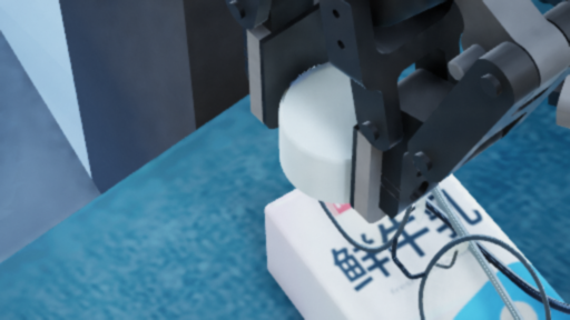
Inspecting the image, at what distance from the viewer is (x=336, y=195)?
0.46 metres

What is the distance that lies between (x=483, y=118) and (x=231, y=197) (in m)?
0.30

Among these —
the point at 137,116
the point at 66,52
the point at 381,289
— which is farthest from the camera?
the point at 66,52

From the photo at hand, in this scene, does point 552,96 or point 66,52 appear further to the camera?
point 66,52

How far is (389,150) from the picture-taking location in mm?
432

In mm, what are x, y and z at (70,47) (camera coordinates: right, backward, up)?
(-119, -987, 63)

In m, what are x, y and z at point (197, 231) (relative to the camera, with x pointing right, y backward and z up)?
(-0.032, -0.655, -0.026)

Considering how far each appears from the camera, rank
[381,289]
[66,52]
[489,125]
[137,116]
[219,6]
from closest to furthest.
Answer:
[489,125] < [381,289] < [219,6] < [137,116] < [66,52]

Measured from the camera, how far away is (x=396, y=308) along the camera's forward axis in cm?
58.6

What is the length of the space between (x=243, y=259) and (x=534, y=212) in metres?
0.11

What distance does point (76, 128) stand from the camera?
1.19 meters

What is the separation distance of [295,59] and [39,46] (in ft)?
2.56

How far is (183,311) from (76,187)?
28.0 centimetres

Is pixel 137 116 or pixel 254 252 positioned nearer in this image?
pixel 254 252

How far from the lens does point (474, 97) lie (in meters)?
0.37

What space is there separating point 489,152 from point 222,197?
10.3 cm

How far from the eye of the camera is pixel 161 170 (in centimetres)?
67.2

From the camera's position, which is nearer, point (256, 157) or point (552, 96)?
point (552, 96)

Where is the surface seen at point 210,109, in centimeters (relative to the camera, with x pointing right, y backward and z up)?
(-3.6, -86.1, 2.4)

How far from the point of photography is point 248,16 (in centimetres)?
44.3

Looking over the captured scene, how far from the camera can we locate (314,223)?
60.7 centimetres

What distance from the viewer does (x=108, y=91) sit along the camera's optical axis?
3.166ft
